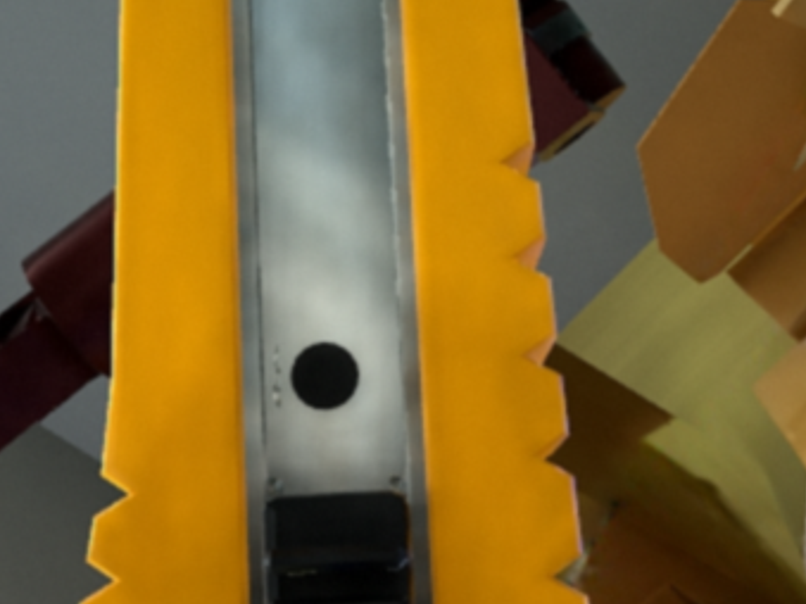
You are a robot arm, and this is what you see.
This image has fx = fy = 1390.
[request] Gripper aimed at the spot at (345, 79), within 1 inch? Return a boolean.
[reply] true
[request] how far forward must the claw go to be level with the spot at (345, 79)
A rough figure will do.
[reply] 0.03 meters
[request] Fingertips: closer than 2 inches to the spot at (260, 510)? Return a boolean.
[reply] true
